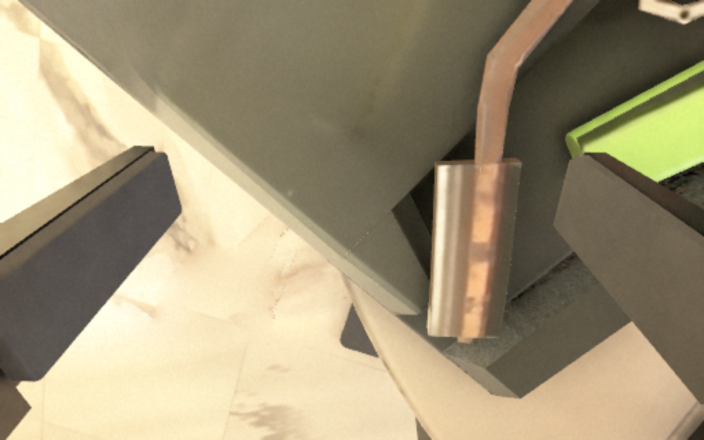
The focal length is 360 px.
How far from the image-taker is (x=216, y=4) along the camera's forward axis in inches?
4.78

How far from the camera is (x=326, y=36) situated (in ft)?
0.388

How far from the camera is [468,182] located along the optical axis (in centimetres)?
12.0

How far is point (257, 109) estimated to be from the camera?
0.425 feet

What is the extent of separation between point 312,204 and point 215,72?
0.058 meters

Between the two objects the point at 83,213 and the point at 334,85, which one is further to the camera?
the point at 334,85

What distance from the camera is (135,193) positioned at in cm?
6.3

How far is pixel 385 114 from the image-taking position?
0.123 metres

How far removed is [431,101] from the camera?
12.0cm

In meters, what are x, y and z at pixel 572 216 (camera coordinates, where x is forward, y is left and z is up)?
(0.071, -0.043, 0.001)

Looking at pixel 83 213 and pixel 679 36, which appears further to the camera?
pixel 679 36

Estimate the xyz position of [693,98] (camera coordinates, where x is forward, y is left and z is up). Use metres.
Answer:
(0.122, -0.115, 0.041)

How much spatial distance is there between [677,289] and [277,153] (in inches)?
4.57

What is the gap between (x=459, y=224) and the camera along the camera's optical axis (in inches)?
4.93

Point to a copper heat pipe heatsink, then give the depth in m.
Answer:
[472, 286], 0.133 m

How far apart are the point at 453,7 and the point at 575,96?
0.203 ft

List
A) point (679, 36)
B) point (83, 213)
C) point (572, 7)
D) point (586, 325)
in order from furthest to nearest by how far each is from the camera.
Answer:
point (586, 325) > point (679, 36) > point (572, 7) > point (83, 213)
